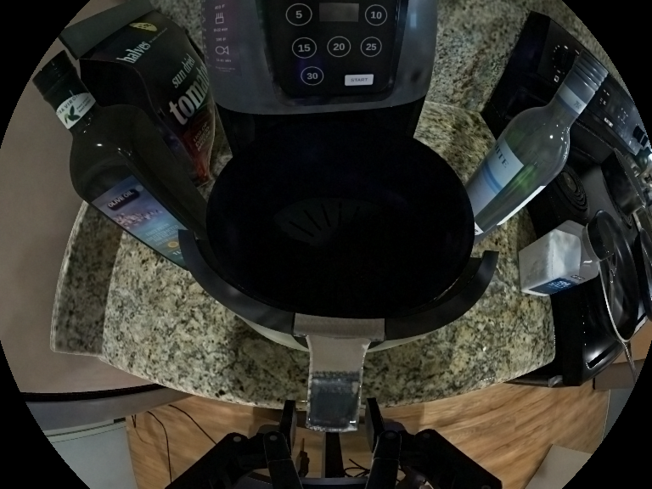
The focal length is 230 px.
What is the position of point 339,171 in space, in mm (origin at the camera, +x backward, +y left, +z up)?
(-272, -16, 88)

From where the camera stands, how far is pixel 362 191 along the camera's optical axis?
0.300m

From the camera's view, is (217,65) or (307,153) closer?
(217,65)

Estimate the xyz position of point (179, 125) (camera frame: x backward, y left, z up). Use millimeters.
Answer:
(-253, 205, 167)

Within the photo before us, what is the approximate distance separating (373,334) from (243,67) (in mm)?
207

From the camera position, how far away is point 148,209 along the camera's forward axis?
16.6 centimetres

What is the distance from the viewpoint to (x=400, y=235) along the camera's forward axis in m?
0.290

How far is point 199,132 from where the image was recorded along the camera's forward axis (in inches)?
11.80

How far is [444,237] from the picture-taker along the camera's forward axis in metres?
0.210

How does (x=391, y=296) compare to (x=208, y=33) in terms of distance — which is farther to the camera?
(x=391, y=296)

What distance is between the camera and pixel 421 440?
0.083 m

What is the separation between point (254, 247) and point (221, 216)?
10.2 cm

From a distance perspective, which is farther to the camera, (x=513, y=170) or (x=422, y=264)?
(x=422, y=264)

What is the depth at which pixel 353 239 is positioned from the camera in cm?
28.6

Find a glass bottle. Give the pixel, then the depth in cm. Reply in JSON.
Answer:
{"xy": [512, 188], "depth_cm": 18.4}

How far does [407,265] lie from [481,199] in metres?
0.122

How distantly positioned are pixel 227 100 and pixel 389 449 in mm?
279

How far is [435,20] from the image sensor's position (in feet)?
0.401
